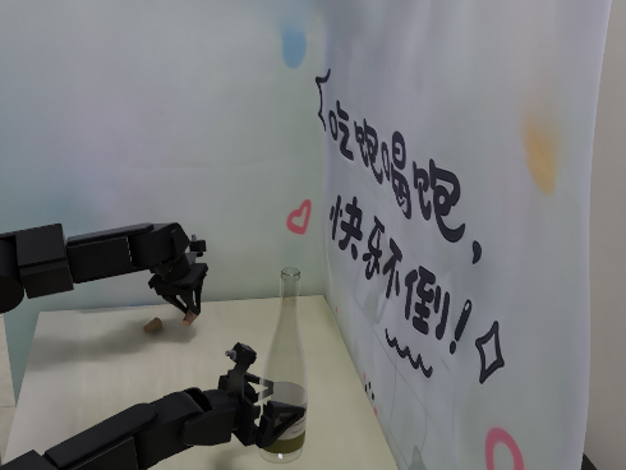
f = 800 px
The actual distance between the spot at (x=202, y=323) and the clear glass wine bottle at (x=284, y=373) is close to 0.52 metres.
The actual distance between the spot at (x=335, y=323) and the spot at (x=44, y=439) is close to 0.62 metres.
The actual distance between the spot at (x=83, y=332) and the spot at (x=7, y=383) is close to 1.28 metres.
